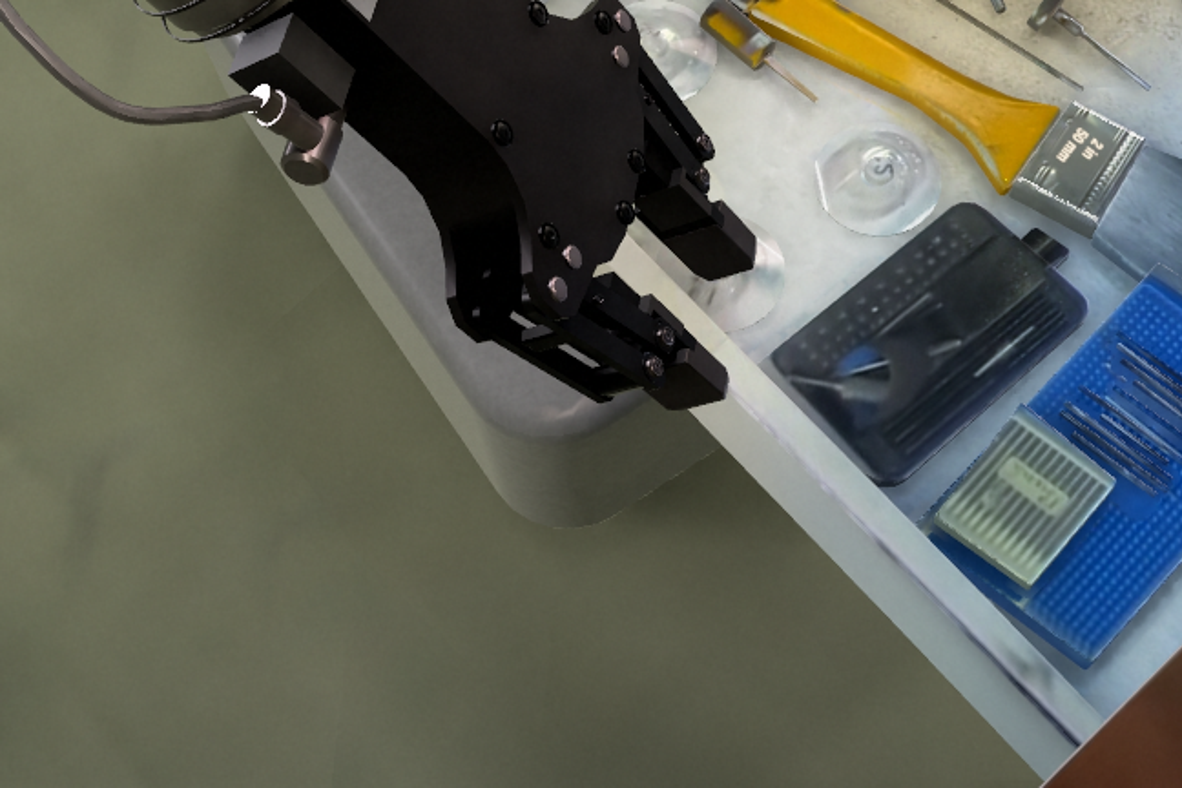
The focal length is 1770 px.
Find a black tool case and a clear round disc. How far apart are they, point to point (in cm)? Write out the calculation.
Black tool case: at (920, 329), depth ≈ 65.8 cm
Clear round disc: at (892, 196), depth ≈ 68.0 cm
Offset in the image plane ≈ 5.3 cm
Depth offset = 68.0 - 65.8 = 2.2 cm
Straight-line distance = sqrt(offset in the image plane^2 + depth offset^2) = sqrt(5.3^2 + 2.2^2) = 5.7 cm
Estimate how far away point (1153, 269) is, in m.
0.663
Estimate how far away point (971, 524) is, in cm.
61.5
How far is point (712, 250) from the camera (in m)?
0.455
